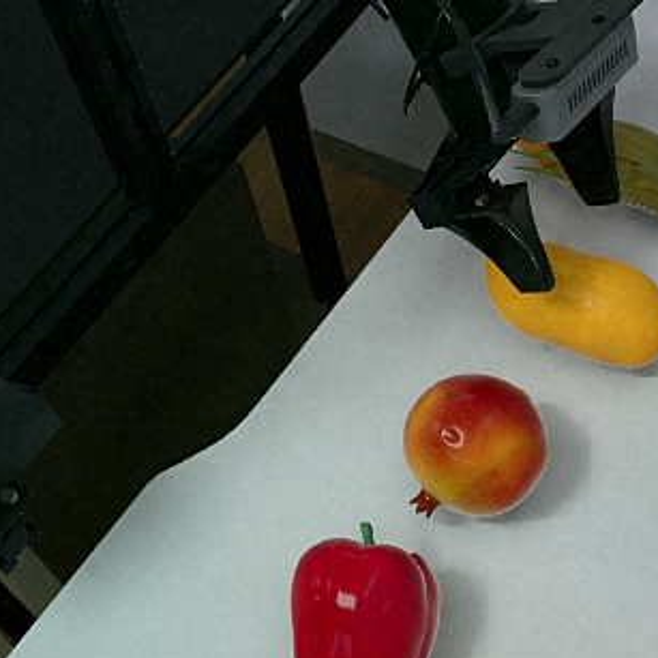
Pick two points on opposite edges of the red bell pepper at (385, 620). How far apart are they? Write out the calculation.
True span ≈ 7.5 cm
Opposite edges: (291, 620), (439, 620)
Span in the image = 439 − 291 = 148 px
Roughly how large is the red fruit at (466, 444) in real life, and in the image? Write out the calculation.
True span ≈ 7.7 cm
Opposite edges: (403, 447), (548, 442)
Span in the image = √((548 − 403)² + (447 − 442)²) = 145 px
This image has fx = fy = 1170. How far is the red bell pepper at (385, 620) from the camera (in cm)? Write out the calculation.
Depth = focal length × true span ÷ span in the image = 1170 × 7.5 ÷ 148 = 59.3 cm
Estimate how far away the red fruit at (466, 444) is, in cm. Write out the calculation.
Depth = focal length × true span ÷ span in the image = 1170 × 7.7 ÷ 145 = 62.1 cm
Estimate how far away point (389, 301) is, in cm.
75.8
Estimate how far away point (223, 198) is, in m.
1.15
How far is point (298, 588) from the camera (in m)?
0.59
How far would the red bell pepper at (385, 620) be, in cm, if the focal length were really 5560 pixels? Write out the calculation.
Depth = focal length × true span ÷ span in the image = 5560 × 7.5 ÷ 148 = 281.8 cm
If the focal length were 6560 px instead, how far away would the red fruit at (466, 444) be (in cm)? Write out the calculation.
Depth = focal length × true span ÷ span in the image = 6560 × 7.7 ÷ 145 = 348.4 cm
